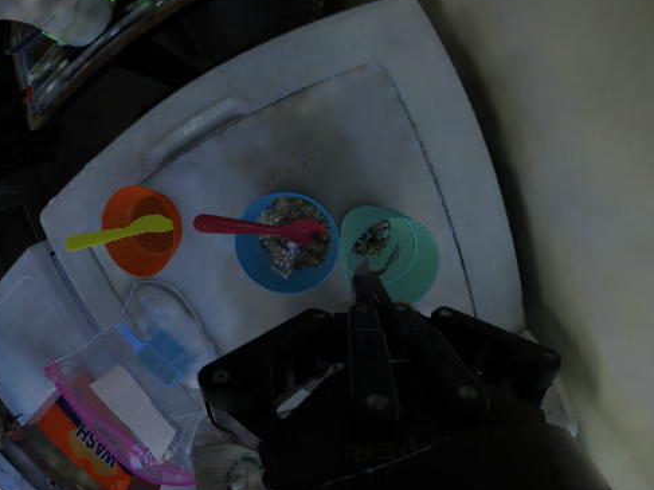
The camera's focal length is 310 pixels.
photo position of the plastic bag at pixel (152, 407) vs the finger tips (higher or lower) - lower
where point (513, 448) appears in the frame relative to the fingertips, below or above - below
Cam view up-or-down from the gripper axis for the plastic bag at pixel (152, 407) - down
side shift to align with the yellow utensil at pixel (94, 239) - left: 0.32 meters
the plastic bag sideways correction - left: 0.22 meters
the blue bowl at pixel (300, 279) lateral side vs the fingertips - left
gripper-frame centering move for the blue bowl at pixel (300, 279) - left: 0.04 meters, down: 0.08 meters
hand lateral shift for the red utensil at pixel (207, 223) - left: 0.14 meters
